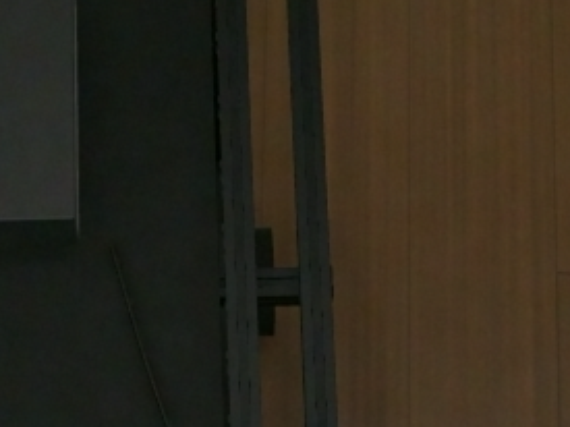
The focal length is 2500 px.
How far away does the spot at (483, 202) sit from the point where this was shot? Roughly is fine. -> about 331 centimeters
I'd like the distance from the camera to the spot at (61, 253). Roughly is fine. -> about 244 centimeters
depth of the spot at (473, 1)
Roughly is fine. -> about 341 centimeters
